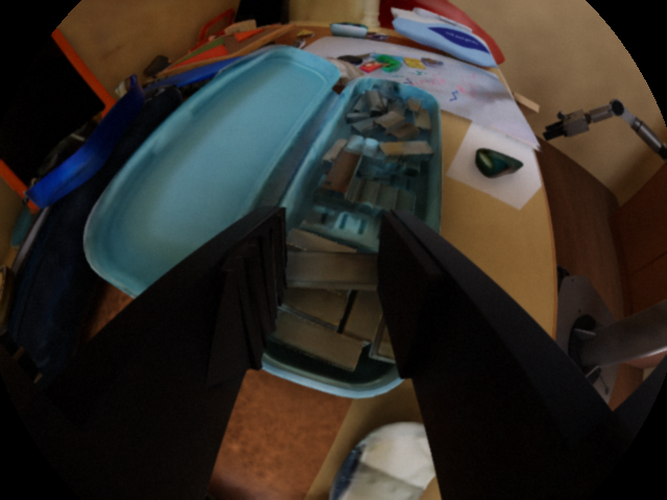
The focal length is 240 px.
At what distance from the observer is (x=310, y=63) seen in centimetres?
17.2

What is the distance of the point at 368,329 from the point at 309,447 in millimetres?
59

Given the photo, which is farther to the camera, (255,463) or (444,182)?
(444,182)

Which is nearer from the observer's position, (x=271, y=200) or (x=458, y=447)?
(x=458, y=447)

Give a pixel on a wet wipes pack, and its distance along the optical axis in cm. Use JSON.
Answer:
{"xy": [444, 40], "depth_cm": 22.9}

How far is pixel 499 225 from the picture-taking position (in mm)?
130

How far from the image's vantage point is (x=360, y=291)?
89 millimetres

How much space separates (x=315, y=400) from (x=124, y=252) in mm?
109

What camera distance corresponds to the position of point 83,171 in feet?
0.229

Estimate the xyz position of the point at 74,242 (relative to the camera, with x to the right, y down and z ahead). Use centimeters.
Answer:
(-12.8, -0.4, 7.2)

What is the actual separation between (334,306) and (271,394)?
0.049 m

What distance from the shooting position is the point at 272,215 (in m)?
0.068

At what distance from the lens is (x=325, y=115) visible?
0.144 meters

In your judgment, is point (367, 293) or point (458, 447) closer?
point (458, 447)

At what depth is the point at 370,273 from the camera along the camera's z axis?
8.4cm

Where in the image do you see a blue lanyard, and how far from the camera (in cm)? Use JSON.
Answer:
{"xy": [85, 155], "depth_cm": 6.7}

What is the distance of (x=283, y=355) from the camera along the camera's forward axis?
95mm

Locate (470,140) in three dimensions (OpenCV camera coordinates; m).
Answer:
(0.115, -0.092, 0.169)

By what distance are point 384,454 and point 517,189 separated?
0.190 meters
